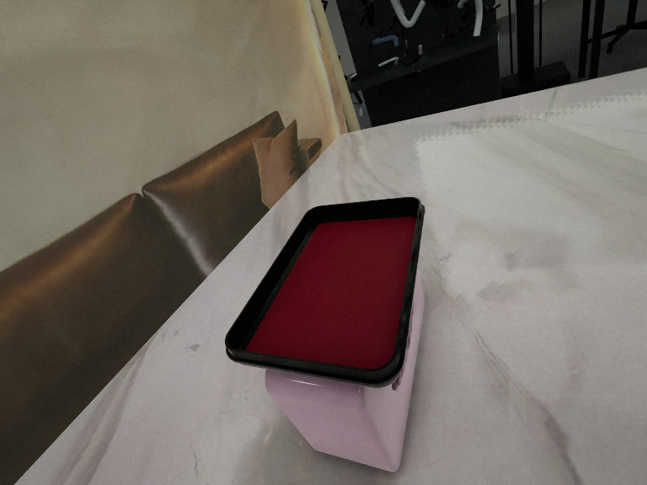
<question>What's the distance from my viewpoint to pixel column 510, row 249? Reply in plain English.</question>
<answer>Pixel column 510, row 249 sits 33.0cm from the camera.</answer>
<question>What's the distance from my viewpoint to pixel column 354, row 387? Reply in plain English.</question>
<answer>Pixel column 354, row 387 appears at a camera distance of 15.6cm.</answer>
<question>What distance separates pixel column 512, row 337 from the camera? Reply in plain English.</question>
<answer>In this image, the depth of pixel column 512, row 337 is roughly 25.4cm.</answer>
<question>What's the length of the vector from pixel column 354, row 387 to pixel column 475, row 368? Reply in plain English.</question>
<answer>A straight line from pixel column 354, row 387 to pixel column 475, row 368 would be 14.2cm long.</answer>
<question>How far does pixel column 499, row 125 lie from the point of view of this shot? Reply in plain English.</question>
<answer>The camera depth at pixel column 499, row 125 is 59.5cm.</answer>
